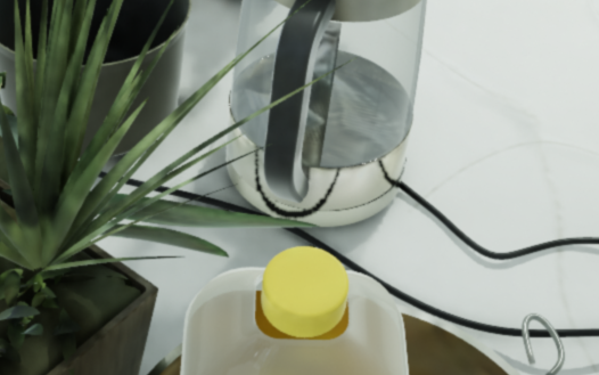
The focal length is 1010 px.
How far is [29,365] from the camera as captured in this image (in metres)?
0.561

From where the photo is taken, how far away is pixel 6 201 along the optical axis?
2.158 ft

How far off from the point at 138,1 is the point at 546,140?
1.298 ft

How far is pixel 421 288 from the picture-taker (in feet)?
2.614

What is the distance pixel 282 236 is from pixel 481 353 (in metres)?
0.240

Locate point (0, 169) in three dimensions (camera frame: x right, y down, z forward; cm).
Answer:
(-19.9, -1.2, 68.9)

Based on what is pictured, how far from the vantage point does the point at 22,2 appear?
89.3 centimetres

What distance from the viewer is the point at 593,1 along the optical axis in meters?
1.108

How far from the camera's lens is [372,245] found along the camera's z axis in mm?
825

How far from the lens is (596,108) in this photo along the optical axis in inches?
38.38

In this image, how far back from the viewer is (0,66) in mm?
814

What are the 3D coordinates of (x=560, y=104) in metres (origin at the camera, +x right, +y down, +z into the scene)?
(0.256, -0.081, 0.975)

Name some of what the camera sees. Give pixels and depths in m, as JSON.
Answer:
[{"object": "oil bottle", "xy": [261, 360], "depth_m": 0.461}]
